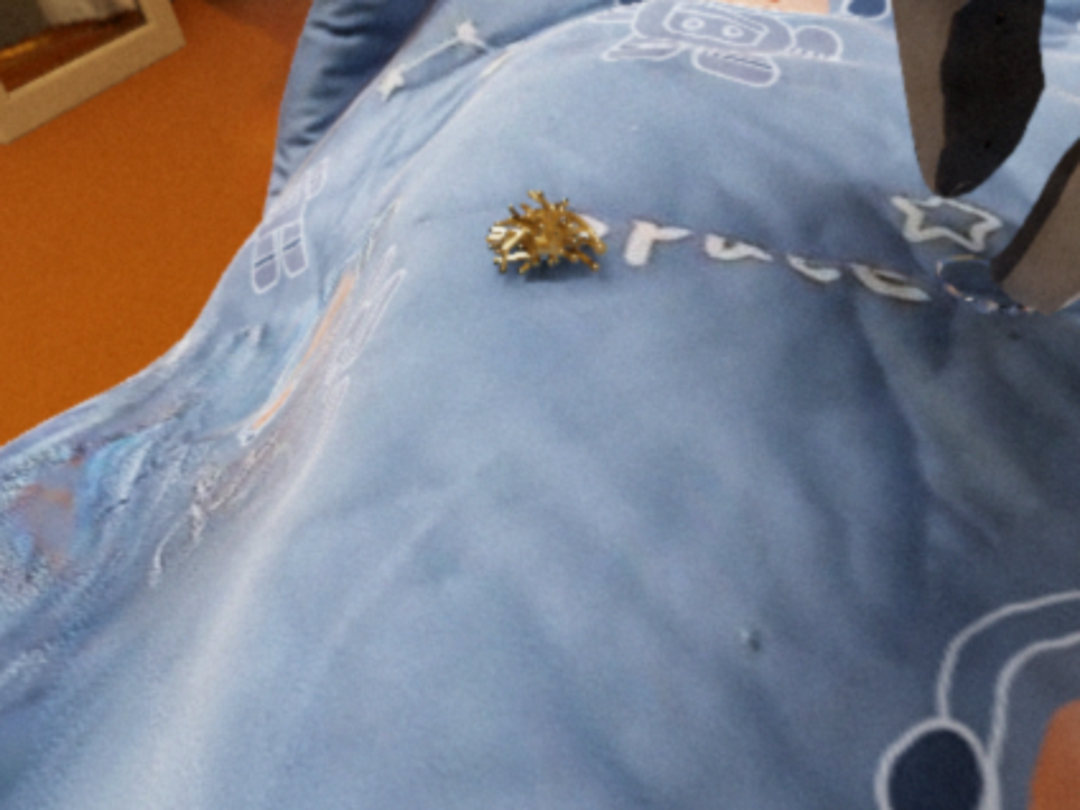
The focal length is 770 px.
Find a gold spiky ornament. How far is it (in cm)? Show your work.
Location: (533, 243)
Opposite edges: (491, 233), (592, 229)
Apparent size = √((592 - 491)² + (233 - 229)²) = 101 px
Actual size ≈ 1.8 cm
Depth = focal length · actual size / apparent size = 770 · 1.8 / 101 = 13.7 cm
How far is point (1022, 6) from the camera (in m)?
0.128
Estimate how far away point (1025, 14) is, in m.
0.129
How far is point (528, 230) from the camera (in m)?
0.135
